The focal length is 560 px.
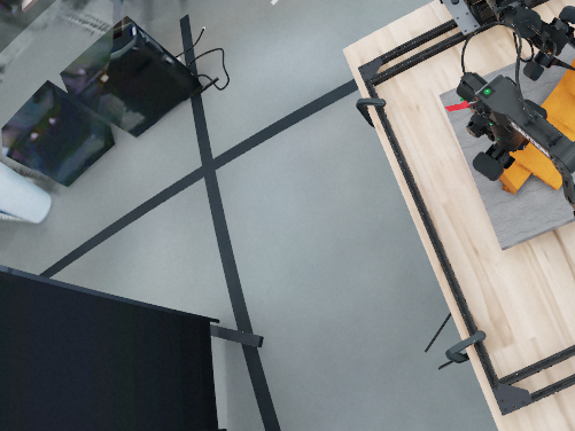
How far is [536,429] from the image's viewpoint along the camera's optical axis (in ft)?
3.24

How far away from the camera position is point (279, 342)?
7.599ft

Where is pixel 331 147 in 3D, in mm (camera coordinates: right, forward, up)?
(195, 2521, 311)

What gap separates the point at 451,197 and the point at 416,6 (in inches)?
65.68

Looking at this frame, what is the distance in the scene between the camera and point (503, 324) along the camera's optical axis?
1.10m

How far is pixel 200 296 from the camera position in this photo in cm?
261.9

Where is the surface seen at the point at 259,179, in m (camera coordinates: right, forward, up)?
(-0.133, 2.669, 0.172)

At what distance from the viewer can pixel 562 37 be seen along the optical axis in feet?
3.12

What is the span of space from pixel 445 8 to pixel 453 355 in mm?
961

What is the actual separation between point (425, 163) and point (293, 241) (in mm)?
1192

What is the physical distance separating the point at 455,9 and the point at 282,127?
1.39 m

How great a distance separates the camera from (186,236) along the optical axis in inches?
109.89

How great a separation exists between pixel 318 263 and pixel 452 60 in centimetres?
117.8

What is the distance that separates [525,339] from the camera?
1.06 metres

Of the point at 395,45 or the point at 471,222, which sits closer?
the point at 471,222

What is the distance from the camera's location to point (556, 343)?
40.41 inches

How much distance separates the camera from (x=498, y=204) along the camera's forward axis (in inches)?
43.94

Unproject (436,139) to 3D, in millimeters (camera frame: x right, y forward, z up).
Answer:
(364, 1331, 191)

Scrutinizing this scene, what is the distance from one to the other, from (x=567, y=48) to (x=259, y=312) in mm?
1694
